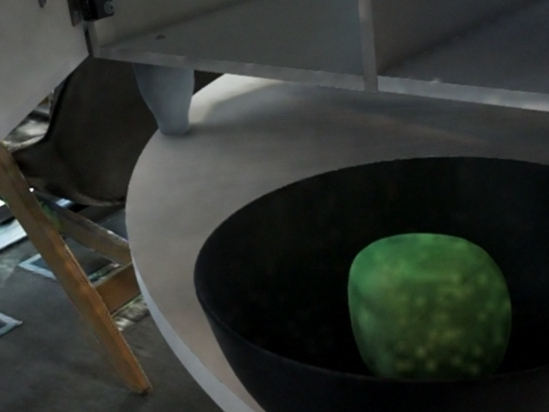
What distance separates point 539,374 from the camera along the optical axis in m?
0.236

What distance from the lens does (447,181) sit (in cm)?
38.6

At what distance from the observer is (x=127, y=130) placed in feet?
5.334

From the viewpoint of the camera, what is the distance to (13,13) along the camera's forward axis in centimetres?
51.0

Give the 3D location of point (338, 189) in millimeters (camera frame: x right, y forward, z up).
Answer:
(29, 386, 7)

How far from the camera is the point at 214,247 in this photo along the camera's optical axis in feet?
1.105

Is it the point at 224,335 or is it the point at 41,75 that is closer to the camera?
the point at 224,335

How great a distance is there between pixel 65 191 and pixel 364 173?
1.315 m

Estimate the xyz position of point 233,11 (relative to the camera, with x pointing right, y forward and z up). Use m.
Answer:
(-0.033, 0.694, 0.155)

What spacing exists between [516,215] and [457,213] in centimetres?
2.6

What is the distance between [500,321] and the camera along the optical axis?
0.302m

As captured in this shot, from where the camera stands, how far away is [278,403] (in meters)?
0.272

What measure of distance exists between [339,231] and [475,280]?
9.6 cm

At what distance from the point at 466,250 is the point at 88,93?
1227 millimetres

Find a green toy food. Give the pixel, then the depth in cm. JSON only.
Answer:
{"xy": [403, 315], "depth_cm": 29.6}

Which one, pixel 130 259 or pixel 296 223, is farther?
pixel 130 259

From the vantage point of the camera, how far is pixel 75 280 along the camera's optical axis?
1.572 meters

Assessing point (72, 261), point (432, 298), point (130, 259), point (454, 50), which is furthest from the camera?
point (130, 259)
